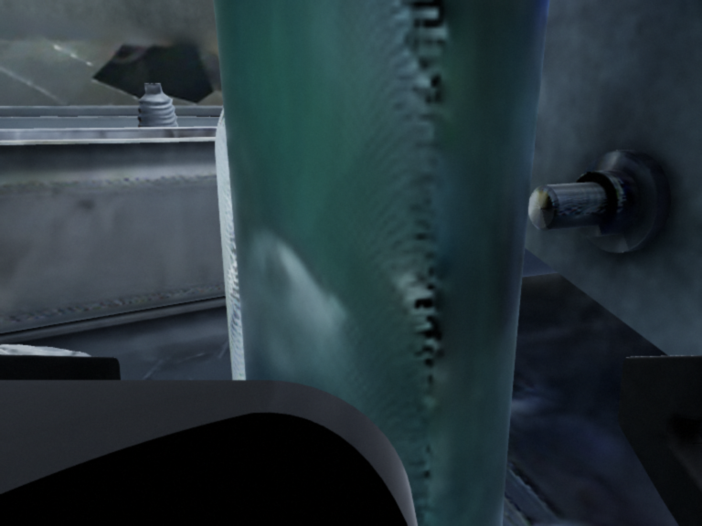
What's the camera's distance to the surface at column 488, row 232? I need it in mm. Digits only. 84
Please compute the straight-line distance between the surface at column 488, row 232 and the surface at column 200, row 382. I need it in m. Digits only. 0.071
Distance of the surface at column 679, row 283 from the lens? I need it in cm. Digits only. 16.9
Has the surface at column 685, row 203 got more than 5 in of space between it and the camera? Yes
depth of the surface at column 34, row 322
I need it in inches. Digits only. 13.5
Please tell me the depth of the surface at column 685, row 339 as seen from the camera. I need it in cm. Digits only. 16.9
